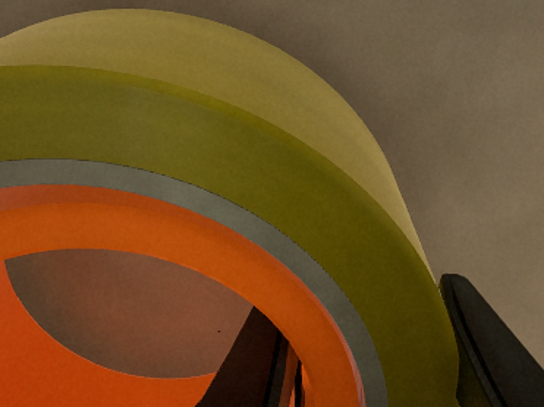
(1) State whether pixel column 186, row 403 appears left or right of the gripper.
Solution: left
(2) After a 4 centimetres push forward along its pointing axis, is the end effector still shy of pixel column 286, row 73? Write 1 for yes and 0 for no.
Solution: 0
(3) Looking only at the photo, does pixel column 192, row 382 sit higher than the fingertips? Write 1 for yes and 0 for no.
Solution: 0
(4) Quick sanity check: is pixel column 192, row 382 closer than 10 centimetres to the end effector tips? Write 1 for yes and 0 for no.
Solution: 1
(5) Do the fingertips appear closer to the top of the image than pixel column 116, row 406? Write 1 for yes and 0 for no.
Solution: 1
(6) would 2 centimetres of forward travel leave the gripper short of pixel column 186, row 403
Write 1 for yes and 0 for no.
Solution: 0
